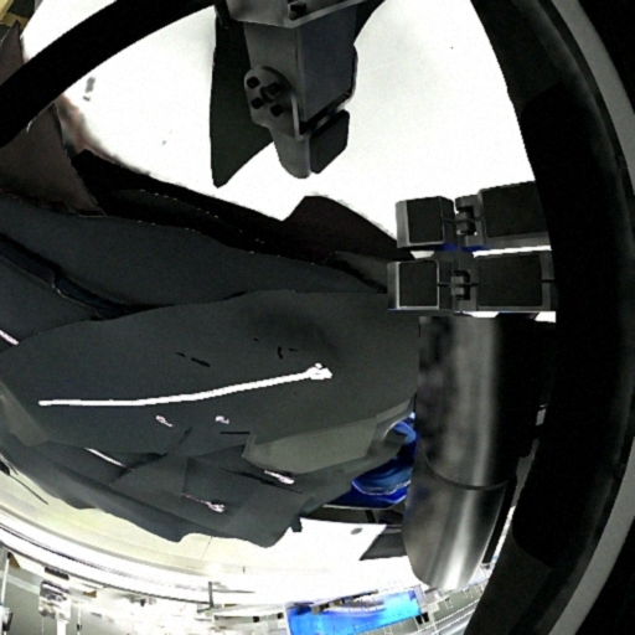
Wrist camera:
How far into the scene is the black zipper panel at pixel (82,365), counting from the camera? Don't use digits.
Seventeen centimetres.
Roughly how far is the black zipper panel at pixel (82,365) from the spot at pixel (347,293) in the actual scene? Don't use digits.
Twenty centimetres.
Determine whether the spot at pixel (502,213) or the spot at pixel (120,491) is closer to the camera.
The spot at pixel (502,213).
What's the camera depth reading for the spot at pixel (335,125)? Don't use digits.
Ten centimetres.
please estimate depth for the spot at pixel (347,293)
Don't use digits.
Twenty-four centimetres.
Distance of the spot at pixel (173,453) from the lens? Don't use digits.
Twenty-one centimetres.
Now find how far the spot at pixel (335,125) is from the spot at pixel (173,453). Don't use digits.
Twenty-four centimetres.
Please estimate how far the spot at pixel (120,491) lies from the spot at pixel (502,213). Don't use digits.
Thirty-six centimetres.
